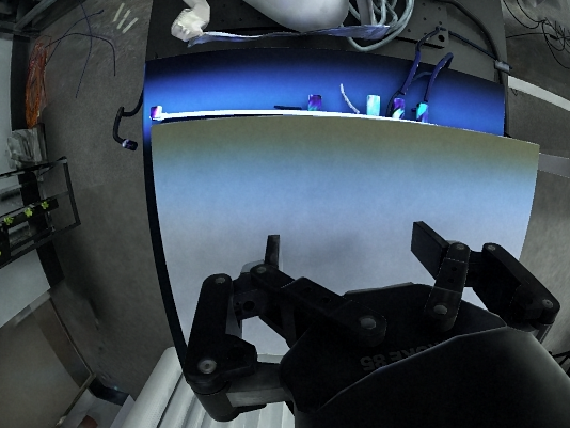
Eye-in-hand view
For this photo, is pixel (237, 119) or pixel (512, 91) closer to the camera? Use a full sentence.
Of pixel (237, 119) and pixel (512, 91), the one in front from the camera's view is pixel (237, 119).

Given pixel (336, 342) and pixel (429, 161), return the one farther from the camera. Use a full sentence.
Between pixel (336, 342) and pixel (429, 161), the one lying at greater depth is pixel (429, 161).

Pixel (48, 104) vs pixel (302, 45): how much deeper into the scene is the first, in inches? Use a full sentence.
The distance from the camera to pixel (48, 104) exceeds that to pixel (302, 45) by 29.8 in.

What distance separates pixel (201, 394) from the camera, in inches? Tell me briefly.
Judging by eye, pixel (201, 394) is 2.5 in from the camera.

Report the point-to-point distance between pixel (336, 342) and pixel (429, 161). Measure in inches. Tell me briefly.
Pixel (336, 342) and pixel (429, 161) are 7.6 in apart.

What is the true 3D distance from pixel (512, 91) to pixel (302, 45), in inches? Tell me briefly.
The straight-line distance between pixel (512, 91) and pixel (302, 45) is 50.4 in.

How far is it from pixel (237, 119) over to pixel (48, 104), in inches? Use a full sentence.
The real-world distance between pixel (237, 119) and pixel (48, 104) is approximately 67.5 in.

